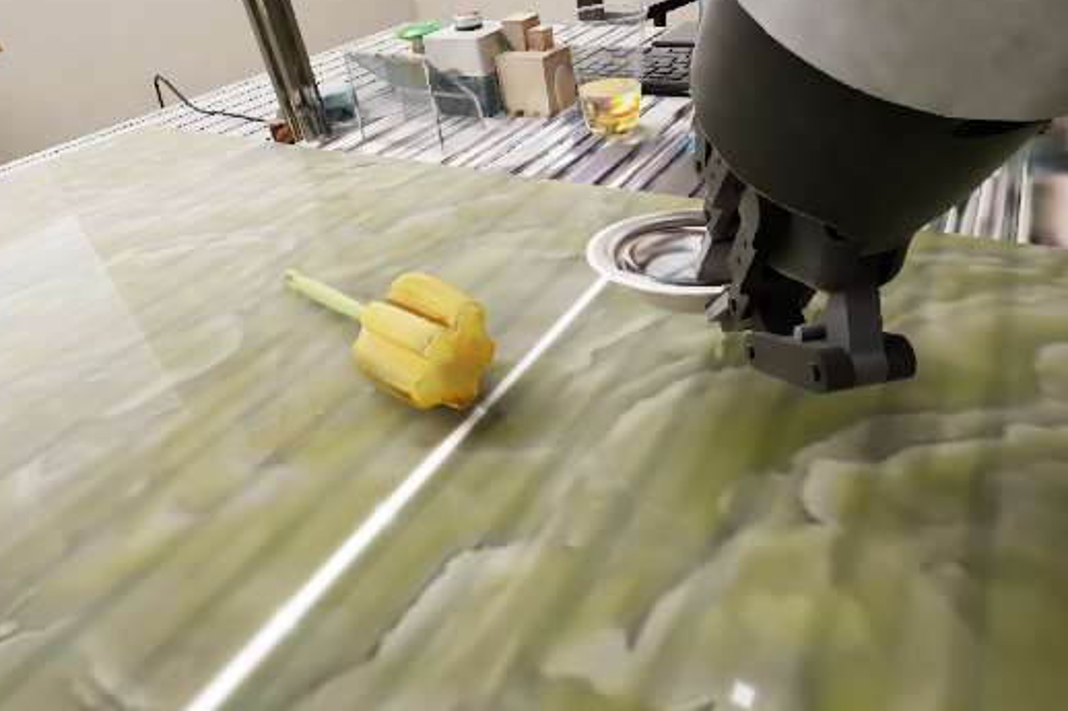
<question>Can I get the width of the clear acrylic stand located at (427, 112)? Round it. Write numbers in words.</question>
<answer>twelve centimetres</answer>
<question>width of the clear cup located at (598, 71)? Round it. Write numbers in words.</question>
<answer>six centimetres</answer>
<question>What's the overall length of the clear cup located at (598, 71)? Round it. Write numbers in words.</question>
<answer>twelve centimetres</answer>
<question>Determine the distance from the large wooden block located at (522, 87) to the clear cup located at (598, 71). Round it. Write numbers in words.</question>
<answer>twelve centimetres</answer>
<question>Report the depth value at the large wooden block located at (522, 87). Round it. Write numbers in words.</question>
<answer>sixty-seven centimetres</answer>
